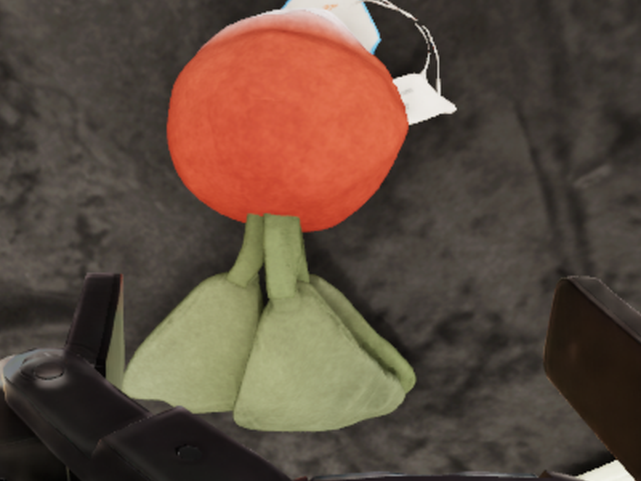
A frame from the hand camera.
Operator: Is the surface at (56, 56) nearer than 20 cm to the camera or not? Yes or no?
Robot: No.
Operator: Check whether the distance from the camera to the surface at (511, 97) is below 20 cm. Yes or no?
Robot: No.
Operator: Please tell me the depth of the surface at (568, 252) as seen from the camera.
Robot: 35 cm.
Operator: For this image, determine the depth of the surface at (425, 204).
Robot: 34 cm.
